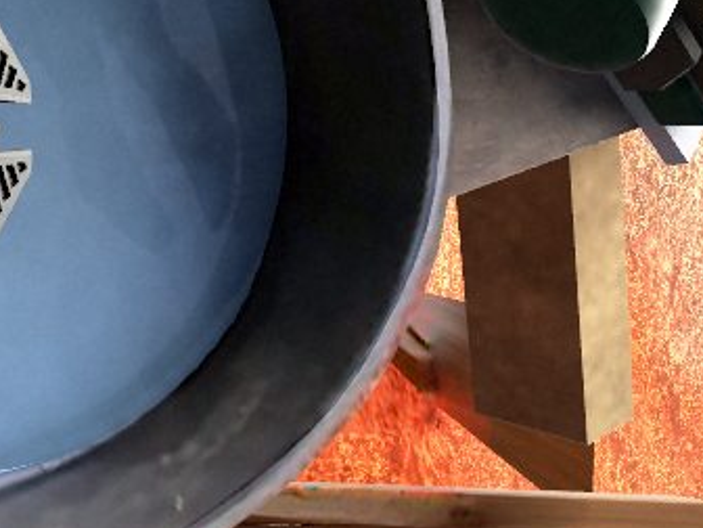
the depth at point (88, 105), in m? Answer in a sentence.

I'd estimate 0.289 meters.

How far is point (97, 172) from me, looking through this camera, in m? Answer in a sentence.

It's about 0.293 meters away.

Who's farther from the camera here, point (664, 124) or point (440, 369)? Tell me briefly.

point (440, 369)

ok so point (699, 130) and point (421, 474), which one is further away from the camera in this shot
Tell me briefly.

Looks like point (421, 474).

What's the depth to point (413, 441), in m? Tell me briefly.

Around 1.308 meters.

